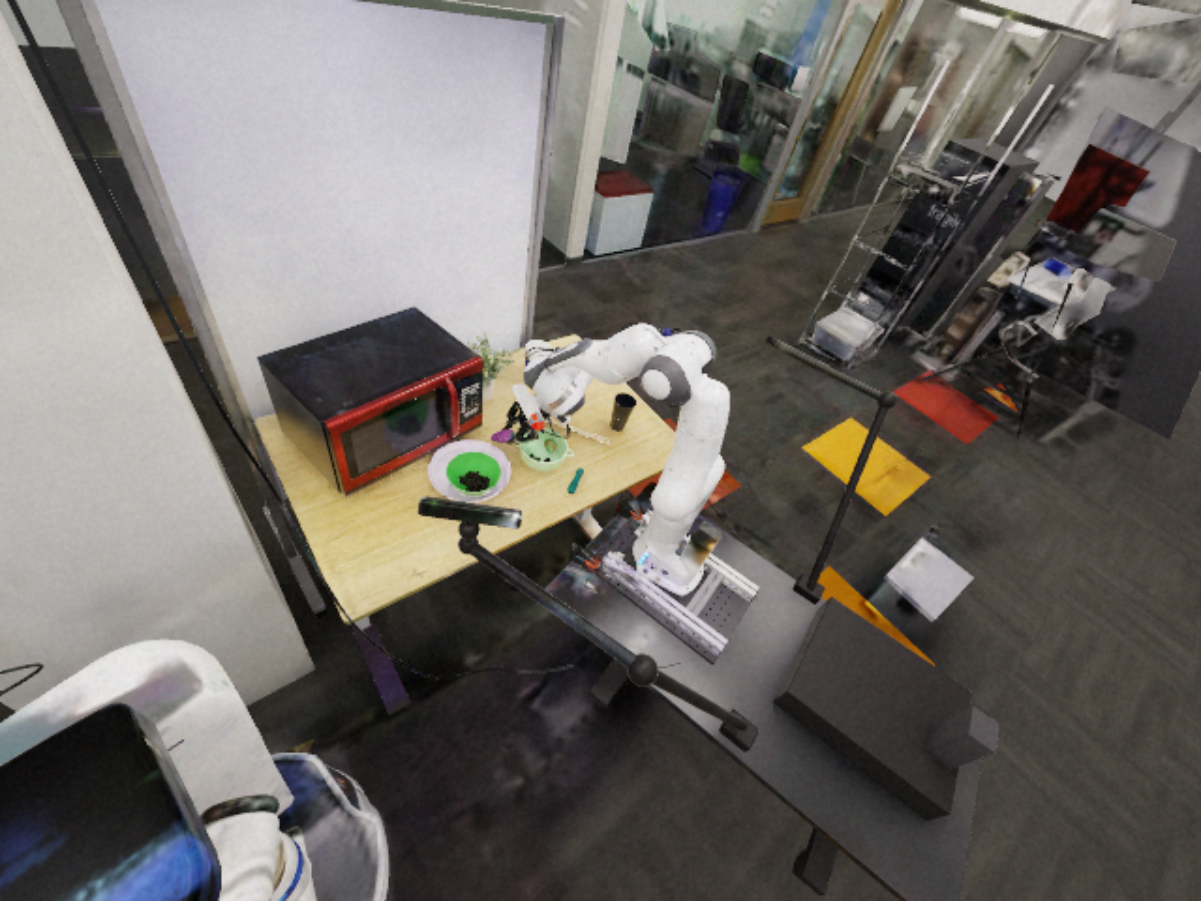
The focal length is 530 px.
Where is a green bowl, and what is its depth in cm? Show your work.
Position in the image: (486, 468)
Endpoints: (446, 474), (501, 474)
Size in the image = 501 - 446 = 55 px
Real size ≈ 15.8 cm
Distance from the camera = focal length · real size / size in the image = 530 · 15.8 / 55 = 152.3 cm
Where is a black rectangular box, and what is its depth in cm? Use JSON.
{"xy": [830, 669], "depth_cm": 139.8}
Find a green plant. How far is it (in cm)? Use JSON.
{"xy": [488, 387], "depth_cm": 174.6}
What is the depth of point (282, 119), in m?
1.21
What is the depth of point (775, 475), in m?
3.10
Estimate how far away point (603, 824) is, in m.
1.77
